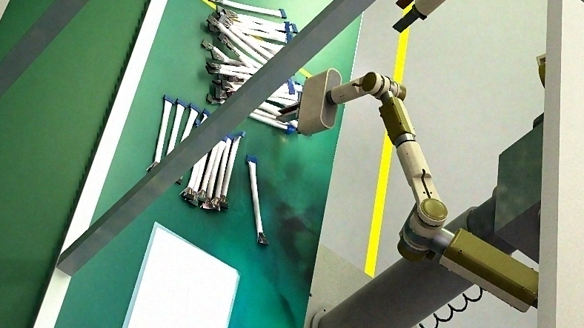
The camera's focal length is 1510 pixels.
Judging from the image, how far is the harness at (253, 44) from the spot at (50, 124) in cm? About 72 centimetres.
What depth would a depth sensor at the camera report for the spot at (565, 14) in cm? About 228 centimetres.
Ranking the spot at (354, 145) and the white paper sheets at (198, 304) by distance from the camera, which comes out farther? The spot at (354, 145).
